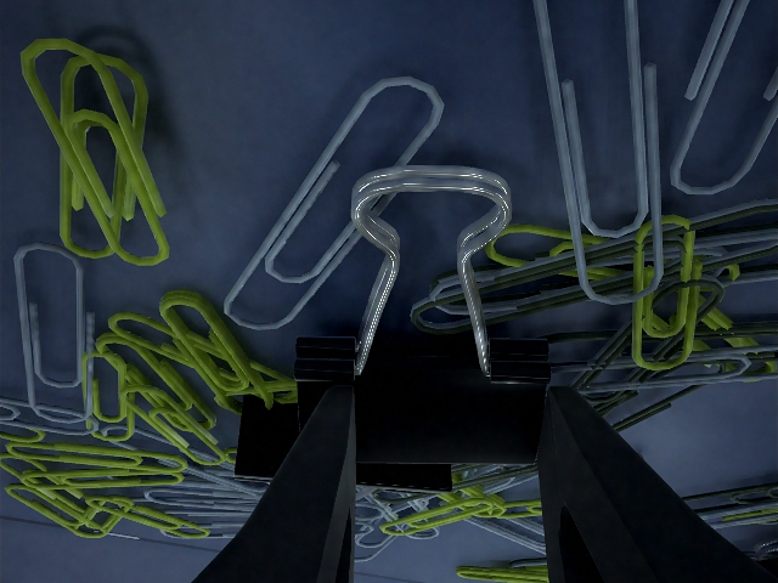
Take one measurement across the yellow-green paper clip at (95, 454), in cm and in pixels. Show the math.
Physical size ≈ 3.0 cm
Edge pixels: (5, 445), (187, 464)
Apparent size = sqrt((187 - 5)^2 + (464 - 445)^2) = 183 px
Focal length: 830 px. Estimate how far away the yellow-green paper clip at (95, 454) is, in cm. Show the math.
Distance from the camera = focal length * physical size / apparent size = 830 * 3.0 / 183 = 13.6 cm
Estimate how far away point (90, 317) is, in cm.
10.6
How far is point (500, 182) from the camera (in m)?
0.081
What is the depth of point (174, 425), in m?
0.133
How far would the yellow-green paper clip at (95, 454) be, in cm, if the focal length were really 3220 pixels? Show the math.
Distance from the camera = focal length * physical size / apparent size = 3220 * 3.0 / 183 = 52.8 cm
